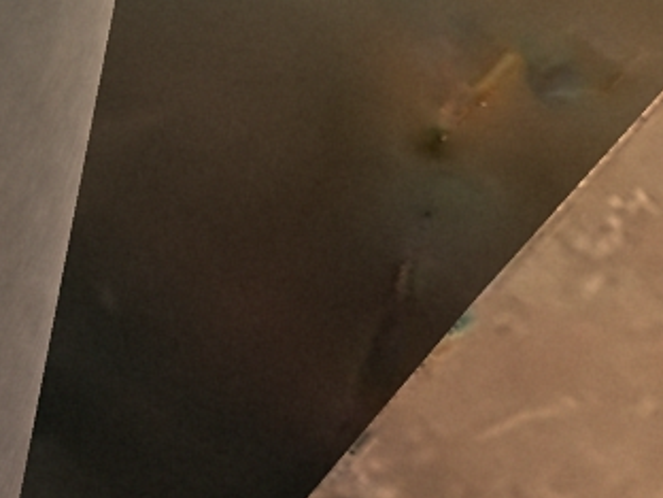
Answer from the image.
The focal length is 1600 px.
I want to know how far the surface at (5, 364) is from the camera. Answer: 321 millimeters
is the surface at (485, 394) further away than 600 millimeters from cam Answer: No
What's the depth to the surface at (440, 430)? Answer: 353 millimeters
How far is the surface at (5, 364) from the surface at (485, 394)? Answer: 109 millimeters
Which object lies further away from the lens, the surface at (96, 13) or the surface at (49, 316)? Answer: The surface at (49, 316)
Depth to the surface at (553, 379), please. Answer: 372 millimeters
